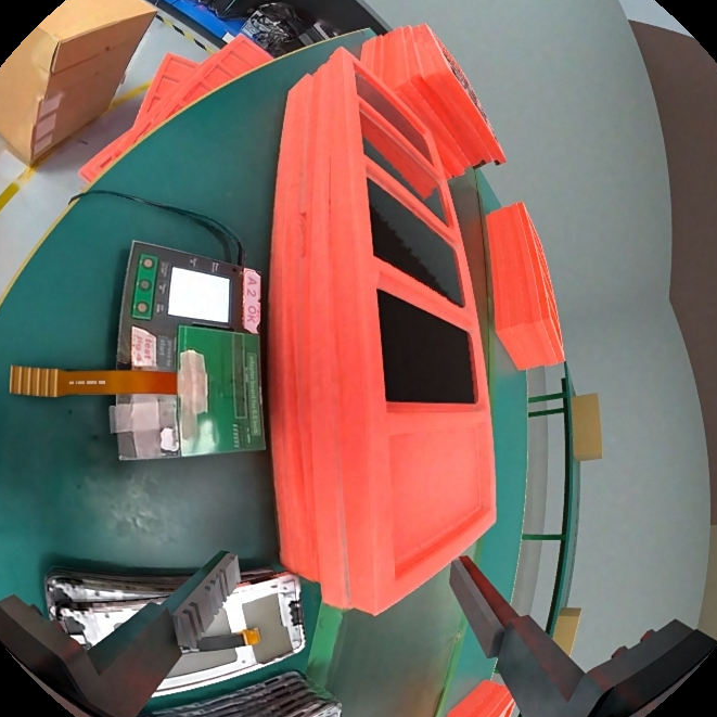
Q: Taking depth into account, what's the distance between the spot at pixel x=365, y=483 and the tray at x=515, y=272? Reply in plain English.
A: The segment joining the spot at pixel x=365, y=483 and the tray at x=515, y=272 has a length of 0.757 meters.
Q: In three-dimensional space, how far apart are the cardboard box at x=104, y=105 and the phone component at x=252, y=693? Reply in plain English.
A: In the real scene, the cardboard box at x=104, y=105 and the phone component at x=252, y=693 are separated by 1.507 meters, point to point.
Q: From where the camera is, is the phone component at x=252, y=693 the more distant one compared to the tray at x=515, y=272? Yes or no?
A: No.
Q: What's the range from the camera to the cardboard box at x=104, y=105? Reply in plain English.
A: In this image, the depth of the cardboard box at x=104, y=105 is roughly 0.609 meters.
Q: Estimate the real-world distance between the spot at pixel x=327, y=76 and the spot at pixel x=322, y=469. Reply in plain English.
A: The vector from the spot at pixel x=327, y=76 to the spot at pixel x=322, y=469 has a length of 0.407 meters.
Q: From the camera's point of view, is the spot at pixel x=365, y=483 more than 0.4 meters away? Yes or no?
A: No.
Q: Where along the depth axis is the spot at pixel x=424, y=519, counting from the camera? Reply in plain English.
A: The spot at pixel x=424, y=519 appears at a camera distance of 0.214 meters.
Q: Estimate the depth separation of the spot at pixel x=494, y=232 relative to the spot at pixel x=315, y=429. Reply in plain English.
A: In this image, the spot at pixel x=494, y=232 is behind the spot at pixel x=315, y=429 by roughly 0.670 meters.
